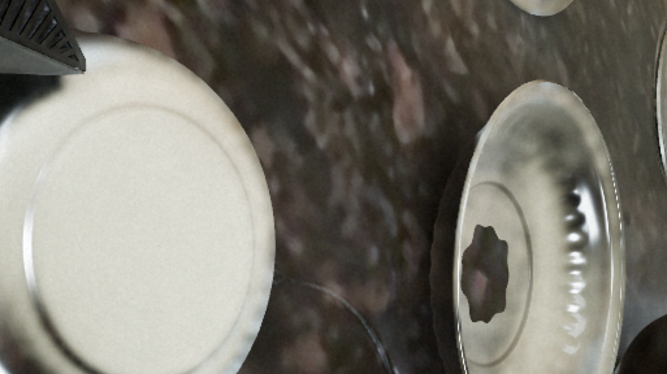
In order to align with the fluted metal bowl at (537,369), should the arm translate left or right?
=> right
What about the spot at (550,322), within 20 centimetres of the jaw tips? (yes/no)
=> no
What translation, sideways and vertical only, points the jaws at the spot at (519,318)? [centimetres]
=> right: 11.7 centimetres; down: 3.9 centimetres
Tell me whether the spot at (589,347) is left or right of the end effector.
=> right
